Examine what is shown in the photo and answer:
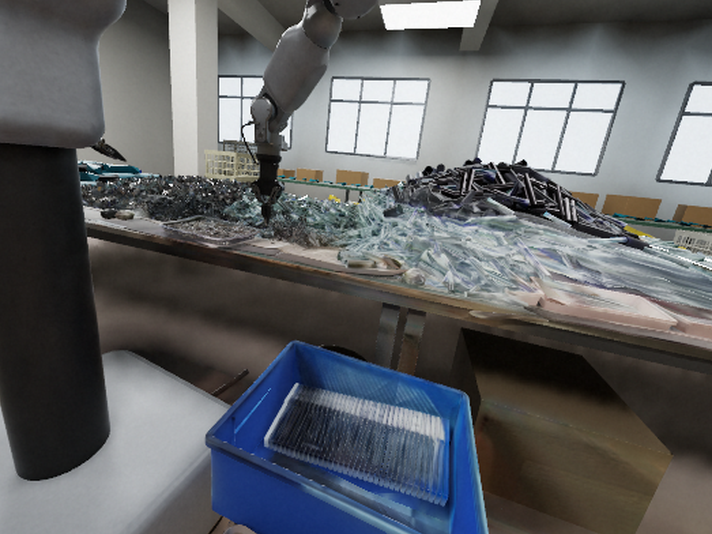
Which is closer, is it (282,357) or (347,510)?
(347,510)

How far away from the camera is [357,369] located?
0.676m

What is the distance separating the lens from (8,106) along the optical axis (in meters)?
0.283

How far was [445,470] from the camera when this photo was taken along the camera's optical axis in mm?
560

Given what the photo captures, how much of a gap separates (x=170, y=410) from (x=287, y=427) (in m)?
0.262

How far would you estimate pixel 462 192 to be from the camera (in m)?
1.041

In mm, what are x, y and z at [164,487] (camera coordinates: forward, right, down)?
(498, -326, 364)

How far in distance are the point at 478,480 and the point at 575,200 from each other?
984 millimetres

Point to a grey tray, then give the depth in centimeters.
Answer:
(257, 230), 87.4 centimeters

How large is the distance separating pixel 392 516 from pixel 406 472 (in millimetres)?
69

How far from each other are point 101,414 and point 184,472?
187mm

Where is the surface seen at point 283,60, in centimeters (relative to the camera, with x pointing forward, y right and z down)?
(56.5, -15.4, -43.9)

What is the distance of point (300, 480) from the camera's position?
0.415 m

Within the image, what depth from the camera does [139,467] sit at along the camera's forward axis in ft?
1.697

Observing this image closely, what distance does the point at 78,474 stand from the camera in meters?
0.490

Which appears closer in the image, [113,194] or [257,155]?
[257,155]

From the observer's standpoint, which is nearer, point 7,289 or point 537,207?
point 7,289

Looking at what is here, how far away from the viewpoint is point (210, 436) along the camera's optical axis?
0.450m
